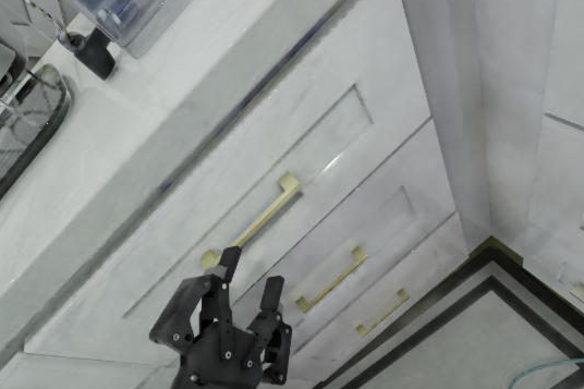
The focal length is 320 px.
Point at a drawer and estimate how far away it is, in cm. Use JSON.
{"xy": [365, 58], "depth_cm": 32.0}
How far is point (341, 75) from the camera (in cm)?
31.9
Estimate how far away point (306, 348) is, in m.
0.697
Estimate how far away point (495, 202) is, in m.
0.677
